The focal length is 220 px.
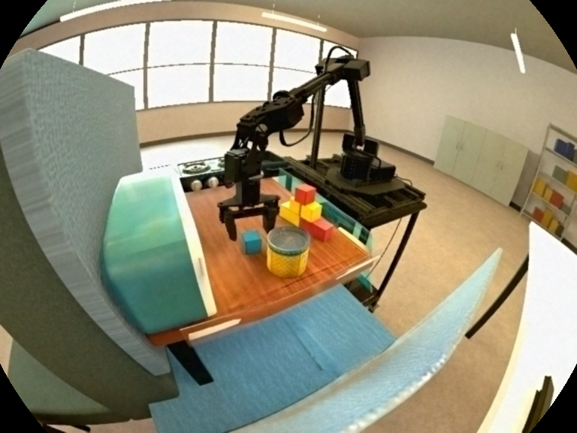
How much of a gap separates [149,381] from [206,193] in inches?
18.30

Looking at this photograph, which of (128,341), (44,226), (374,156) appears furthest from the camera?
(374,156)

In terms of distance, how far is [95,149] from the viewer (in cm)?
18.8

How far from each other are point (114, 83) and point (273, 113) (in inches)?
12.03

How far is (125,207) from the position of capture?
198mm

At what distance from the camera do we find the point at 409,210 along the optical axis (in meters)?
0.651

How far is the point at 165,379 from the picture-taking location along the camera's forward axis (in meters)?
0.297

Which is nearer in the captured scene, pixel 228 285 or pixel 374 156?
pixel 228 285

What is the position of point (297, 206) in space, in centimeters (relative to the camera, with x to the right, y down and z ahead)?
(1.9, -2.0, 44.0)

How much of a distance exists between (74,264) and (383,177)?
72.5 cm

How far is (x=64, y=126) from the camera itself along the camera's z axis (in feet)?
0.347

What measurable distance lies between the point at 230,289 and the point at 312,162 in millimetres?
661

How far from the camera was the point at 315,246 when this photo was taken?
0.414 m

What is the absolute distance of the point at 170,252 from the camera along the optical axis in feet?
0.569

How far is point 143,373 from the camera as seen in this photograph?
238mm

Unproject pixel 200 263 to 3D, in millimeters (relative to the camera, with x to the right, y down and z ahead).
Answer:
(-81, 43, 191)

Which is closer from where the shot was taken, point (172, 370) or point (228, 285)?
point (228, 285)

